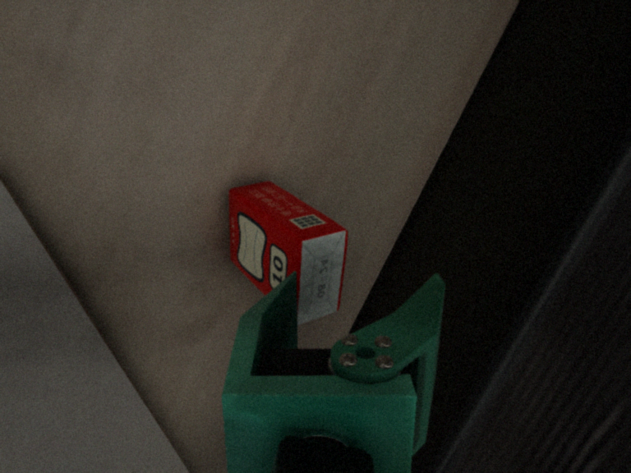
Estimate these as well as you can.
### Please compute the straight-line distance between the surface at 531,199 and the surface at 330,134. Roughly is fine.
0.13 metres.

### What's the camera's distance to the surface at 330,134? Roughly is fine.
0.29 metres.

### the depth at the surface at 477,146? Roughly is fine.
0.33 metres.

